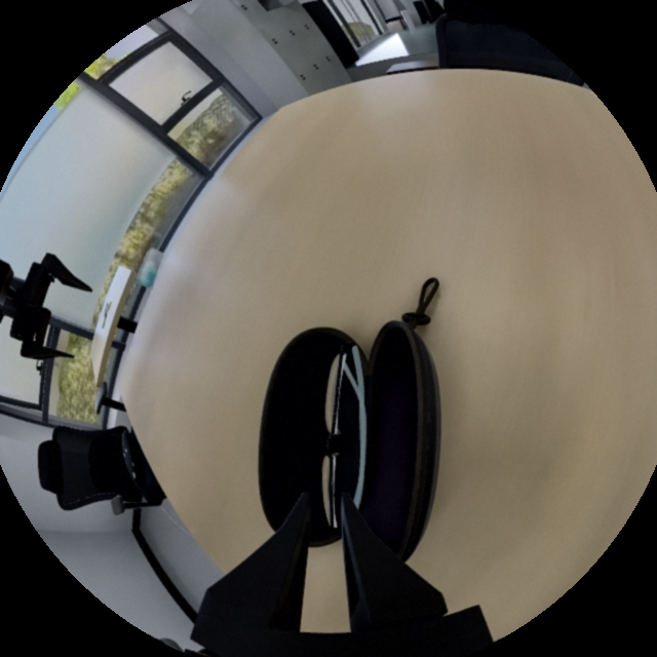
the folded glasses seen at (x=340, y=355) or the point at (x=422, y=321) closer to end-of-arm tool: folded glasses seen at (x=340, y=355)
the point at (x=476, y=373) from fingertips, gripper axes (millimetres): 105 right, 45 up, 55 forward
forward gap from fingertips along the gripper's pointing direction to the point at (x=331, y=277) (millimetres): 154
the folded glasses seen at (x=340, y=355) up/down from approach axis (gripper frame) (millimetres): 56 up
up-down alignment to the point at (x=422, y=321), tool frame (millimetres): 79 up
